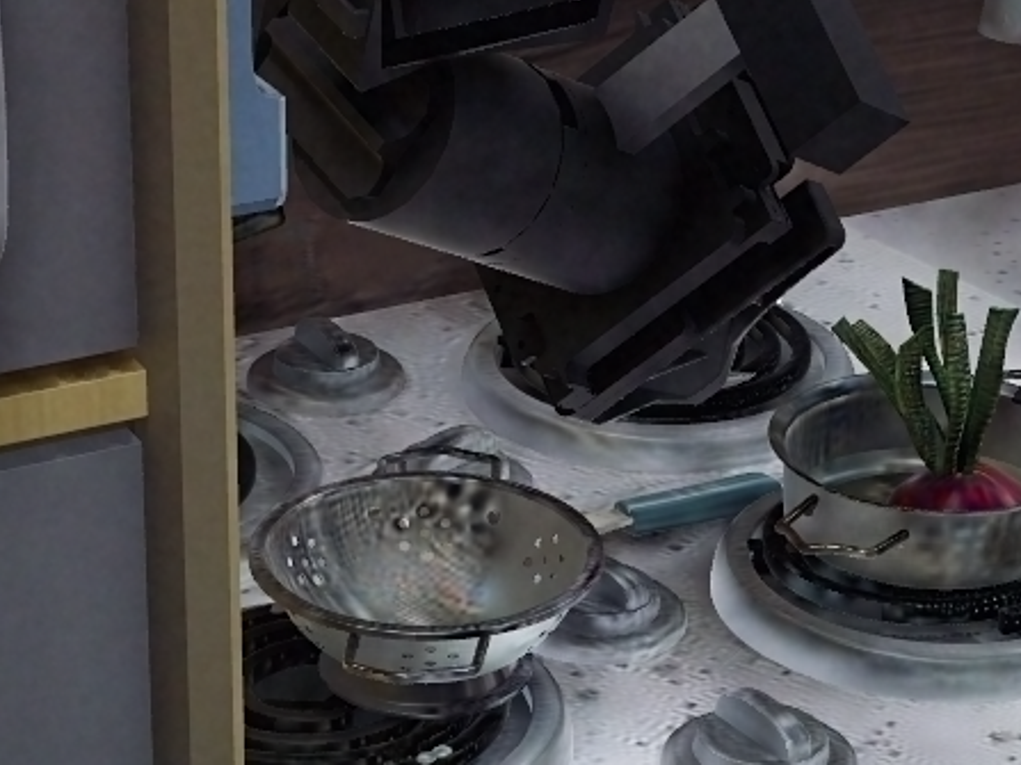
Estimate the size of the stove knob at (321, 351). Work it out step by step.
Physical size ≈ 3.5 cm
Opposite edges: (276, 351), (379, 351)
Apparent size = 379 − 276 = 103 px
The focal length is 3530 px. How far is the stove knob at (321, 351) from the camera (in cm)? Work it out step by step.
Distance from the camera = focal length × physical size / apparent size = 3530 × 3.5 / 103 = 120.0 cm
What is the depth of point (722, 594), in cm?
106.0
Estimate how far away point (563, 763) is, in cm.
97.3
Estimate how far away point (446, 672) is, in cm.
91.9
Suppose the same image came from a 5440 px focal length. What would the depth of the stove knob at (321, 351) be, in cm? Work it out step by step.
Distance from the camera = focal length × physical size / apparent size = 5440 × 3.5 / 103 = 184.9 cm
